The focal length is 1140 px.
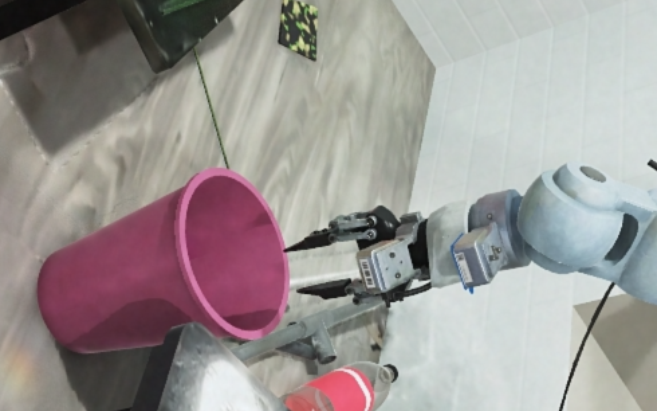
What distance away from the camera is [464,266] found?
3.303ft

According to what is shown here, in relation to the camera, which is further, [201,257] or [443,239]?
[201,257]

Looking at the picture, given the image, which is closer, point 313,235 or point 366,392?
point 313,235

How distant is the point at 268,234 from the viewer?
132.0 centimetres

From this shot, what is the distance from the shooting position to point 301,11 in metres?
1.995

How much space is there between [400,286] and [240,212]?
30.0 centimetres

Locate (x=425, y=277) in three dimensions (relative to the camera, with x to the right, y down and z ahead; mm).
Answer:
(95, 70, 1106)

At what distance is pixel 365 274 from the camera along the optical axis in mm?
1066

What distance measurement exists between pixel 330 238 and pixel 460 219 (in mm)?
146

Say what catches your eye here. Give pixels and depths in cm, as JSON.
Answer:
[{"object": "pink bucket", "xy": [111, 297], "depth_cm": 123.4}, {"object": "grey pipes", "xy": [292, 333], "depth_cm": 164.2}, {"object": "camouflage square panel", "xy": [292, 22], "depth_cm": 196.0}]

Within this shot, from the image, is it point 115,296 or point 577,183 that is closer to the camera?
point 577,183

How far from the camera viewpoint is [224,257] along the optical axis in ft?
4.415

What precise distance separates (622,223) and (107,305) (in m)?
0.552

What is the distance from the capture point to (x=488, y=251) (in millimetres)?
1009

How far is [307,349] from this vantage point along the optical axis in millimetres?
1702

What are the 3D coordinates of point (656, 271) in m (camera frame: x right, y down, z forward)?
(0.305, 0.062, 1.042)

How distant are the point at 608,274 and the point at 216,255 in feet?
1.608

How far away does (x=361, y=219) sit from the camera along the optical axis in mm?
1121
